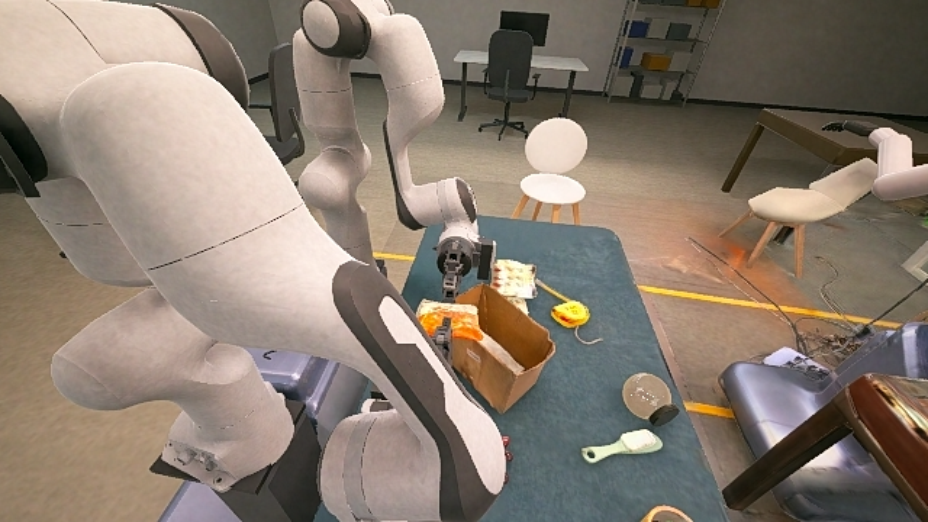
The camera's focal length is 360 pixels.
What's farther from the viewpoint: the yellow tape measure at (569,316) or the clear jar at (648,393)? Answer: the yellow tape measure
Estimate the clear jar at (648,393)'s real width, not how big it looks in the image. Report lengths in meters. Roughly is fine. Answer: approx. 0.09 m
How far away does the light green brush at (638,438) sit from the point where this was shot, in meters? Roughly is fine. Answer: approx. 0.72 m
